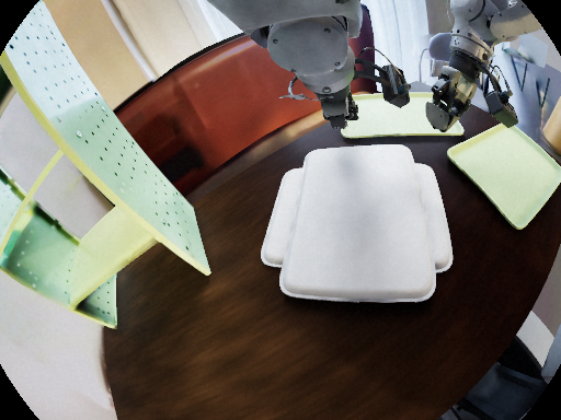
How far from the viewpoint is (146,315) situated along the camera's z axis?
35.4 cm

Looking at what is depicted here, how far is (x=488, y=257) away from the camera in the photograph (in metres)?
0.220

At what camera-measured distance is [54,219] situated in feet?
1.038

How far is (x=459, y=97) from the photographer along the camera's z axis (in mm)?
254

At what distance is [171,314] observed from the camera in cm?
34.1

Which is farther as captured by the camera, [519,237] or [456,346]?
[519,237]

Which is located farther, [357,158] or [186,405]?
[357,158]

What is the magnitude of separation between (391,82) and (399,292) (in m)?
0.292

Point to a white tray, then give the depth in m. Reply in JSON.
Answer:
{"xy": [371, 242], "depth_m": 0.280}

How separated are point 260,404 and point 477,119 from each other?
751mm

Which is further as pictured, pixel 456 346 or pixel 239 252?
pixel 239 252

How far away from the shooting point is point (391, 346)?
0.214 metres

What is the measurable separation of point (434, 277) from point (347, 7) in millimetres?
302

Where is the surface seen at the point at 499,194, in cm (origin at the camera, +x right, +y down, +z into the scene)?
(39.7, -2.9, 25.9)

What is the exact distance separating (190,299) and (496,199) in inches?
22.88

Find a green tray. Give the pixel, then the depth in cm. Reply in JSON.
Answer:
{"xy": [515, 155], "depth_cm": 27.8}

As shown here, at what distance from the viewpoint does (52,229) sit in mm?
300

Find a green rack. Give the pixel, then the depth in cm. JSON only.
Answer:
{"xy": [111, 248], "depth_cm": 30.8}

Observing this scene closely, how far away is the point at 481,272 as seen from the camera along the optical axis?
0.214 metres

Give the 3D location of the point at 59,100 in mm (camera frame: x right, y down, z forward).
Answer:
(-261, -130, 141)
